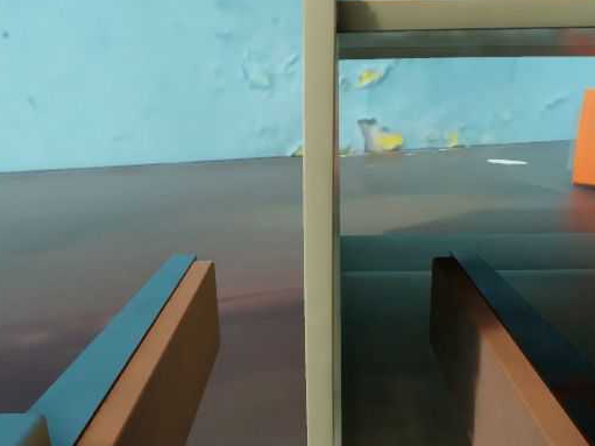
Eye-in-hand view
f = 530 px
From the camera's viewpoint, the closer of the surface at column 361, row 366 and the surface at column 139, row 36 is the surface at column 361, row 366.
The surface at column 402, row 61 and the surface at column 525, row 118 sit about 0.153 m from each other.
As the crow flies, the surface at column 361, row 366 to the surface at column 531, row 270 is 0.097 m.
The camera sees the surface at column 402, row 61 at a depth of 0.491 m.
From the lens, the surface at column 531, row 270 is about 0.200 m away.
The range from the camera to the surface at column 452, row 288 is 0.071 m.
